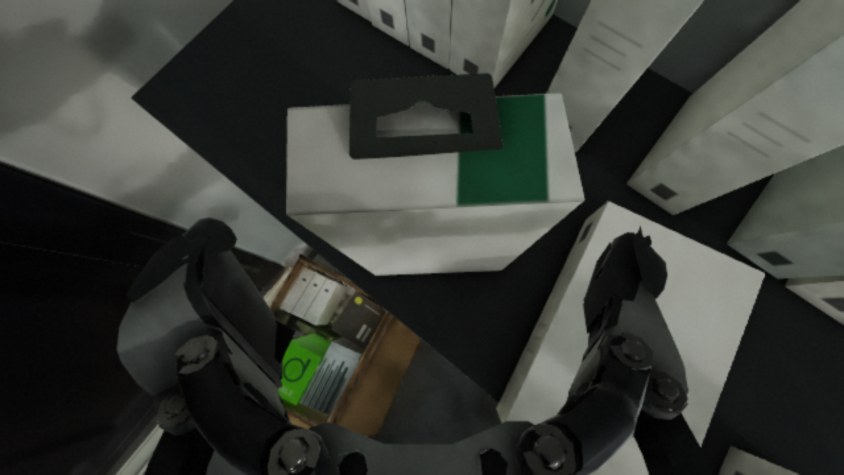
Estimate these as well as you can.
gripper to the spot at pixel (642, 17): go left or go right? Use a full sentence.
To bring the tool in line with the spot at pixel (642, 17), nudge it right.
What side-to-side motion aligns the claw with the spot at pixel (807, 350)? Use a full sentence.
To be in line with the spot at pixel (807, 350), the fingertips should slide 27.5 cm to the right.
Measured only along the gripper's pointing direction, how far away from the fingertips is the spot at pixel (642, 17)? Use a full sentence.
Along the gripper's pointing direction, the spot at pixel (642, 17) lies ahead of the fingertips by 9.7 cm.
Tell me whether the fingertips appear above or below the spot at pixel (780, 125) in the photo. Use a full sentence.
The fingertips appear below the spot at pixel (780, 125) in the photo.
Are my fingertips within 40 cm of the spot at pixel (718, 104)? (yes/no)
Yes.
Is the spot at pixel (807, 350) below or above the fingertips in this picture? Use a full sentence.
The spot at pixel (807, 350) appears below the fingertips in the picture.
